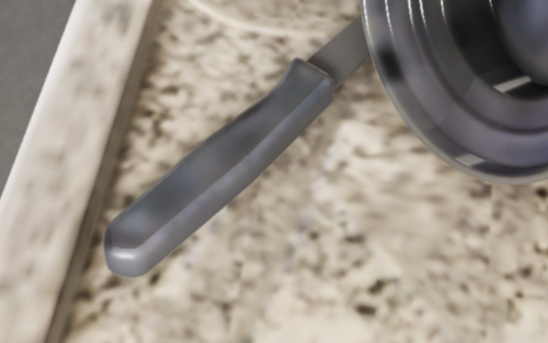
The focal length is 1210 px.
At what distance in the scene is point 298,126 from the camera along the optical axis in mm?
364

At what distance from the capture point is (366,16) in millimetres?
371

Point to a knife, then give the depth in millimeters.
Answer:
(166, 215), 334 millimeters

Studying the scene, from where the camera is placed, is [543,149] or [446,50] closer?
[543,149]

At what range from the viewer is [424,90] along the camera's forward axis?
37.0 centimetres

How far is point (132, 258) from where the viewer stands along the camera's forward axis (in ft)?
1.067

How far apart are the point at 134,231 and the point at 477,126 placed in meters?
0.106

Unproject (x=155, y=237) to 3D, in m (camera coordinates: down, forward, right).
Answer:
(0.018, 0.329, -0.032)

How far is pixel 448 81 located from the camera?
0.367 metres

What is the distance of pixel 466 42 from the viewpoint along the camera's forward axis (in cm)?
36.6

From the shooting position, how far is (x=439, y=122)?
1.207ft

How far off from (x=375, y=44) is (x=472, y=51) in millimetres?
30

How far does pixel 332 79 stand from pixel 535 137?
7.1cm

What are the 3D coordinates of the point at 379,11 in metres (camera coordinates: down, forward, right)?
(-0.049, 0.373, 0.032)

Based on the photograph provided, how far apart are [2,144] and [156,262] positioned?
29.3 centimetres

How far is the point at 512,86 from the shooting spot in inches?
14.04
